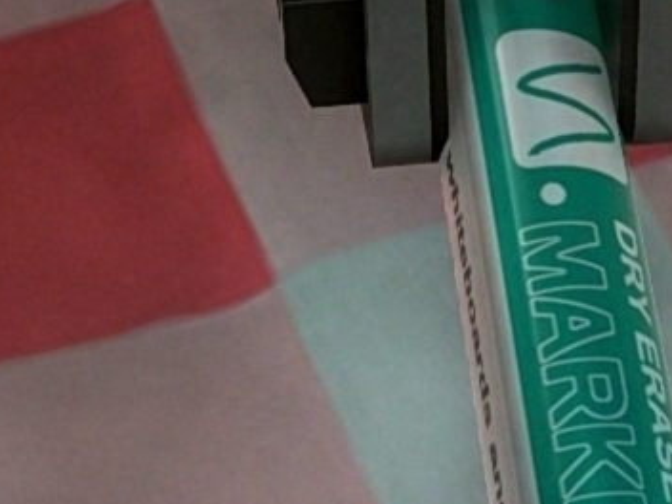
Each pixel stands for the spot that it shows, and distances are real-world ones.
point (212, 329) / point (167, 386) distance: 9 mm
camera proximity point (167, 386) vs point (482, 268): Point (482, 268)
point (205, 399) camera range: 332 mm
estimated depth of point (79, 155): 349 mm
